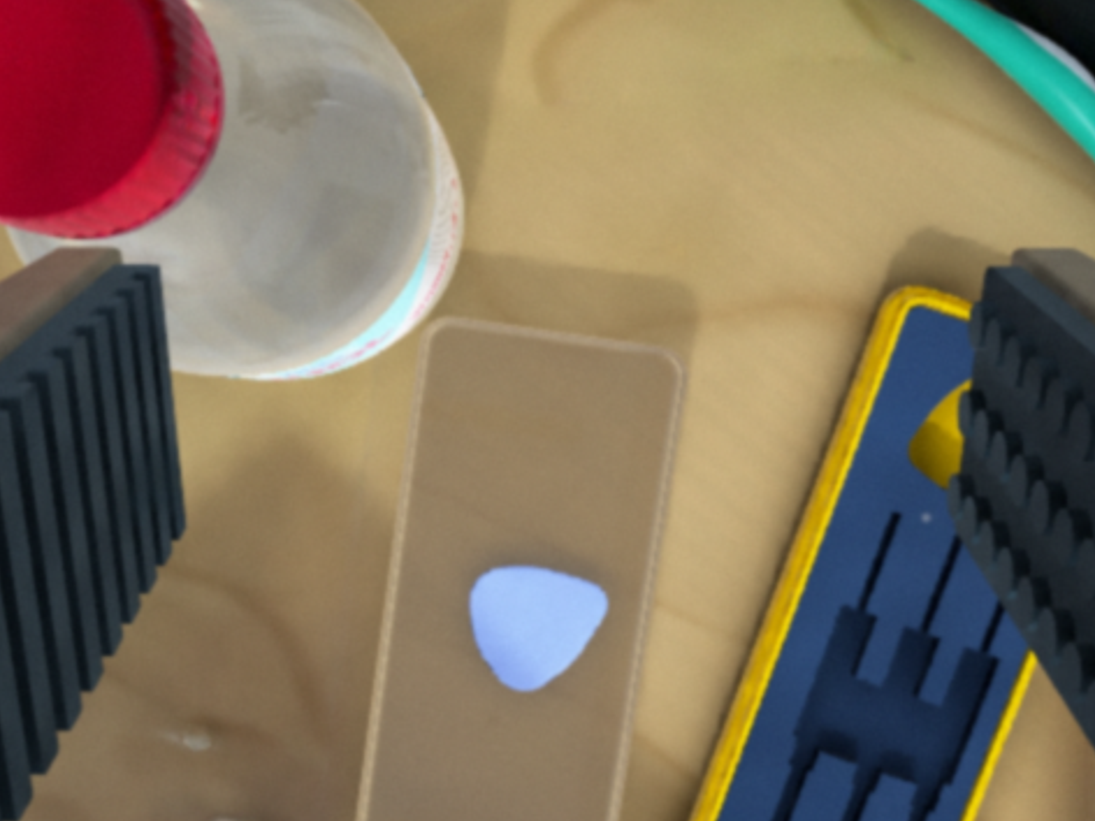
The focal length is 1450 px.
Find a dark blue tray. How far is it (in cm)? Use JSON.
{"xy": [915, 703], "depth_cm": 33.9}
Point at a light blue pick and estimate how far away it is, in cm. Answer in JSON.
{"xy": [555, 618], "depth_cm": 34.2}
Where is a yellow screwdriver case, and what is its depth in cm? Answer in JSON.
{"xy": [701, 819], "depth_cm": 34.2}
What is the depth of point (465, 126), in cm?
33.2
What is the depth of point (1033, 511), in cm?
8.3
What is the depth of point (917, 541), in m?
0.330
